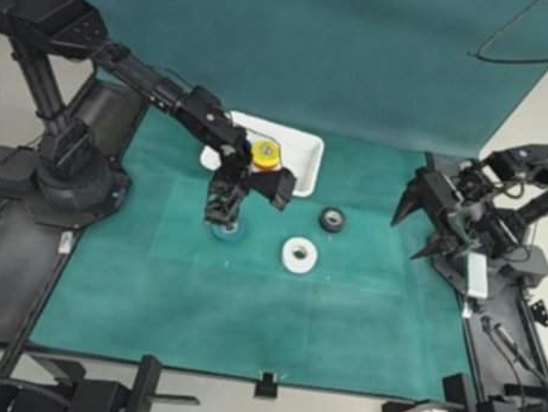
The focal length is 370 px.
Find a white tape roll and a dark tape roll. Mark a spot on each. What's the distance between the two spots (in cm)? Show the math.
White tape roll: at (305, 244), depth ≈ 84.7 cm
Dark tape roll: at (328, 211), depth ≈ 92.2 cm
Difference in the image plane ≈ 9.0 cm
Depth difference = 92.2 − 84.7 = 7.5 cm
Distance = √(difference in the image plane² + depth difference²) = √(9.0² + 7.5²) = 11.7 cm
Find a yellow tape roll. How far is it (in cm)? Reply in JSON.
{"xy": [263, 162], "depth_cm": 97.6}
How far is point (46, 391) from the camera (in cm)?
31.3
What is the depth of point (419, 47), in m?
0.96
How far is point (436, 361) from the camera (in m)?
0.78
